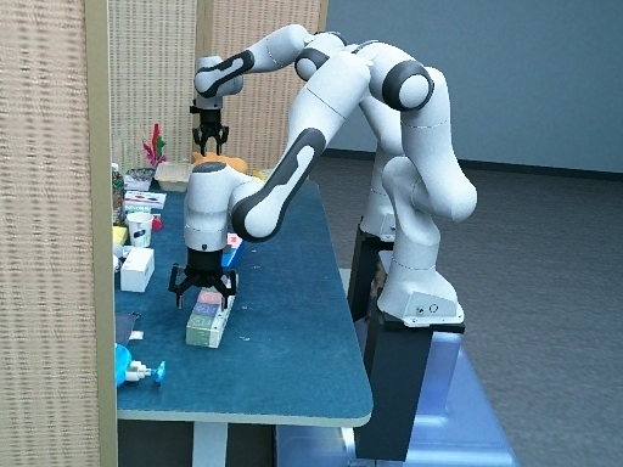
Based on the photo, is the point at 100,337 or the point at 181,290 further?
the point at 181,290

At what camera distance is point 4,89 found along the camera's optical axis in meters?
0.965

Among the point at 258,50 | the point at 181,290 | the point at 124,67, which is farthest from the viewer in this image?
the point at 124,67

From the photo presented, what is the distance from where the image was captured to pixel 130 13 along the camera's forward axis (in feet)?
7.945

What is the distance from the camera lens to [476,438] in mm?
1992

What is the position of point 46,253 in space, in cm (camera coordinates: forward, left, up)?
(108.4, 43.8, -3.3)

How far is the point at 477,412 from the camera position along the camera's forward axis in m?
2.105

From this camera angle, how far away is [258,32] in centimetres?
260.9

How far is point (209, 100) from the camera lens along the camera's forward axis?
89.13 inches

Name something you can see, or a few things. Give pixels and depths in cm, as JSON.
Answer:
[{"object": "white box", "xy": [133, 274], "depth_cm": 164.0}, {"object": "colourful feathery decoration", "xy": [156, 141], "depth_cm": 246.5}, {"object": "white paper cup", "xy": [138, 237], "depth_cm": 186.7}, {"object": "blue pump bottle", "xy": [135, 367], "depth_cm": 129.5}]

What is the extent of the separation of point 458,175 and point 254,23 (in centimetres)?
142.3

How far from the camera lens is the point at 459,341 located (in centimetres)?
194.4

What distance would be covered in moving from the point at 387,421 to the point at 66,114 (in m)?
1.195

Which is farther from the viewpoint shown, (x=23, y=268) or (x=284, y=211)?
(x=284, y=211)

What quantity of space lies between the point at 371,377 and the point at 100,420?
2.428 feet

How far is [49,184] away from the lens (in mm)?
1036

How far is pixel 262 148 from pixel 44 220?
71.07 inches

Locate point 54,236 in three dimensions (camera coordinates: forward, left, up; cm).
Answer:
(107.3, 42.2, -0.5)
